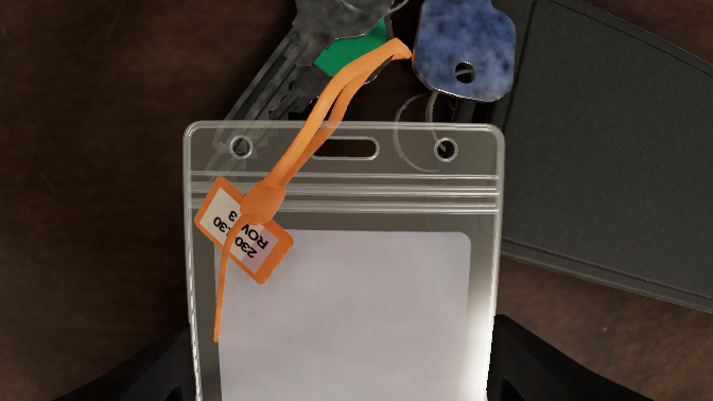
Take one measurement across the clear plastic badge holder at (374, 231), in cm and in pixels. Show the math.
Actual size ~ 6.7 cm
Edge pixels: (184, 231), (501, 231)
Apparent size = 501 - 184 = 317 px
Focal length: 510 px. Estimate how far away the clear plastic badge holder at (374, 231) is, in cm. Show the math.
Depth = focal length * actual size / apparent size = 510 * 6.7 / 317 = 10.8 cm
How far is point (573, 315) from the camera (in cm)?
11.5
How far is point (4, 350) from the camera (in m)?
0.118
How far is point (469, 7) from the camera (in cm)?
10.7
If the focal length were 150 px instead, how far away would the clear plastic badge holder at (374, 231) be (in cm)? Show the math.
Depth = focal length * actual size / apparent size = 150 * 6.7 / 317 = 3.2 cm
